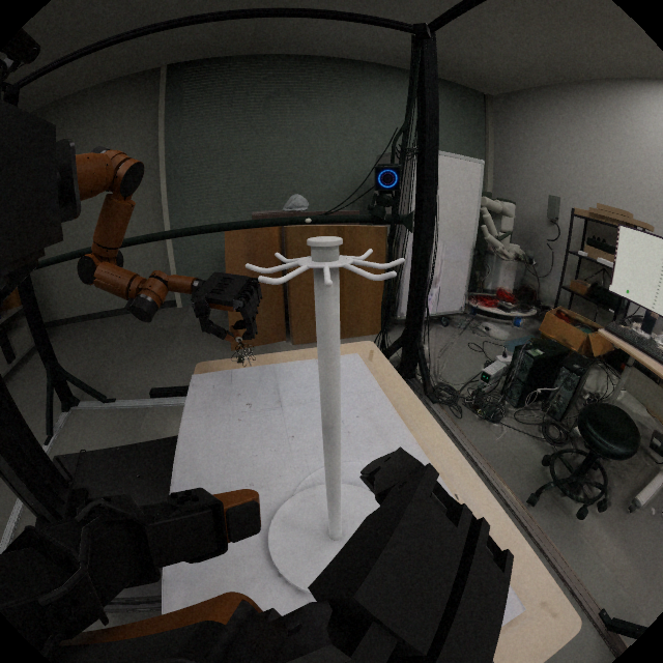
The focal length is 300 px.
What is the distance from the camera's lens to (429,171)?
1.292 meters

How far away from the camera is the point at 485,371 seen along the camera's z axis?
63.63 inches

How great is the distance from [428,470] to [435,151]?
1.582 meters

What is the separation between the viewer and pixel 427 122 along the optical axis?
46.13 inches

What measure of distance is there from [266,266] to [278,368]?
1341 millimetres

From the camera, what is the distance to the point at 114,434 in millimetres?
1302

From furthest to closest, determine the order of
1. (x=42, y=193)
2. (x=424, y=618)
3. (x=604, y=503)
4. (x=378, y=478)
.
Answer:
(x=604, y=503)
(x=42, y=193)
(x=378, y=478)
(x=424, y=618)

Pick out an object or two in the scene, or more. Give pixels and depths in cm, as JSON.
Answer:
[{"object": "white hanging stand", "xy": [314, 531], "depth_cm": 38.9}]

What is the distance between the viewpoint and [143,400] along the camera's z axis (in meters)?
1.564

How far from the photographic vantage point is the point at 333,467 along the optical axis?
0.292 metres

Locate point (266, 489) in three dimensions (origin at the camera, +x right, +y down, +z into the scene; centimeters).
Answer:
(-11.5, 28.1, 47.2)

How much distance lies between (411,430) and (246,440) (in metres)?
0.363

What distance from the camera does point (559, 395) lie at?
1.333 meters

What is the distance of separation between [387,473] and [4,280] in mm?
562

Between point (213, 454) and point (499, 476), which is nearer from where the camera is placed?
point (213, 454)

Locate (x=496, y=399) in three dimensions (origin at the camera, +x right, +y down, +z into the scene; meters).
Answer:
(1.008, 0.414, 1.603)

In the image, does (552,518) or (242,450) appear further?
(552,518)

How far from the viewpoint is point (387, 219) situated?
134.5 centimetres
